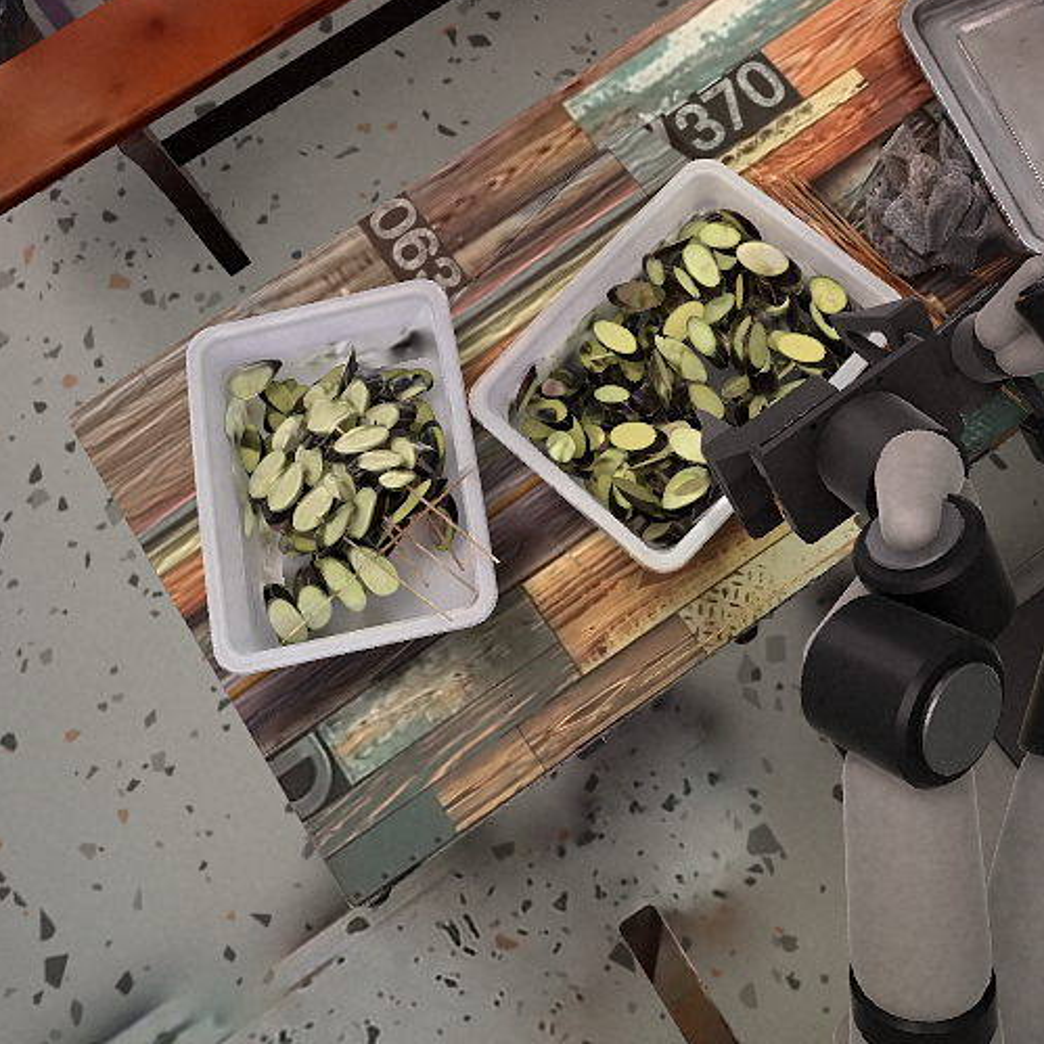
[request] how wide would u say the crumpled grey rag at pixel column 942, row 222 is
In m, please. A rough figure will do. Digits only.
[reply] 0.11
[request] Camera-to-crumpled grey rag at pixel column 942, row 222 range (m)? A rough figure will do. Digits only.
[reply] 1.16
